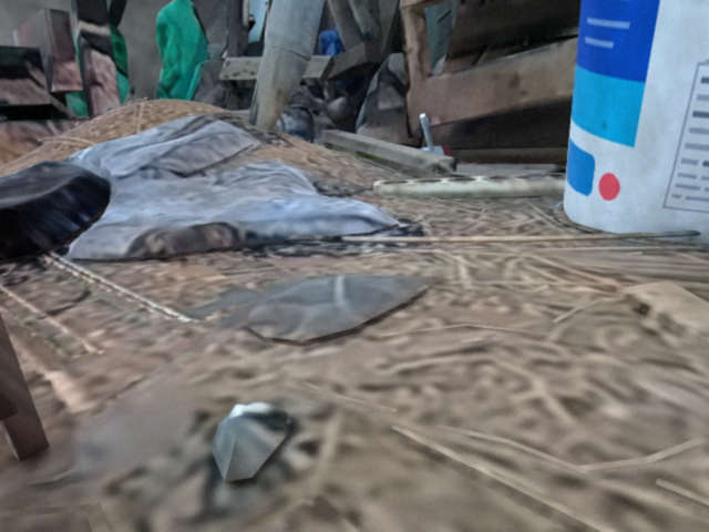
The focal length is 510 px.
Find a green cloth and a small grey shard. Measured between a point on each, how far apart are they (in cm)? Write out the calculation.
Green cloth: pixel (187, 48), depth: about 121.4 cm
Small grey shard: pixel (249, 429), depth: about 18.1 cm
Gap across the image: about 67.5 cm
Depth gap = 121.4 - 18.1 = 103.3 cm
Distance = sqrt(gap across the image^2 + depth gap^2) = sqrt(67.5^2 + 103.3^2) = 123.4 cm
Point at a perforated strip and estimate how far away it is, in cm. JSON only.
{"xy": [478, 183], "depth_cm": 67.9}
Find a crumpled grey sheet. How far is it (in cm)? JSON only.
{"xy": [177, 147], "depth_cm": 64.4}
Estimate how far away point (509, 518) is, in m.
0.154
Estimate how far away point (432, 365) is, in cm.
24.7
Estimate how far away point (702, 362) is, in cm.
23.9
